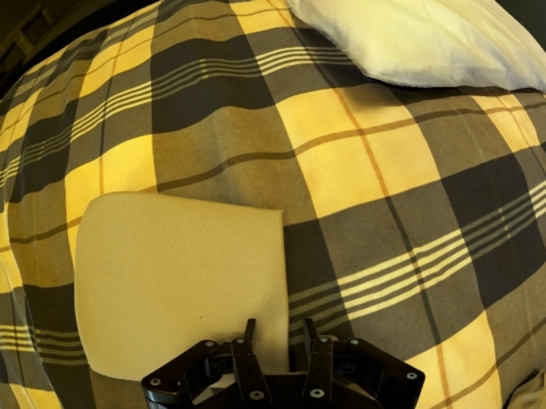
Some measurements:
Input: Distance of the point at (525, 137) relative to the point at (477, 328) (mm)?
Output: 320 millimetres
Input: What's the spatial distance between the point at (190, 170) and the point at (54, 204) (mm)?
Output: 216 millimetres
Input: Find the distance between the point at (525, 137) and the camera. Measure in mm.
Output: 238 millimetres
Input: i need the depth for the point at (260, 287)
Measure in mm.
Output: 185 millimetres
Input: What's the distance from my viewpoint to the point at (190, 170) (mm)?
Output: 243 millimetres
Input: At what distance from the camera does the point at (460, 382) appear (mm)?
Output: 153 millimetres
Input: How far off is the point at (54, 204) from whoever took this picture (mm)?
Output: 240 millimetres
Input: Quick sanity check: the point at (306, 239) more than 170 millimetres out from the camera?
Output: yes
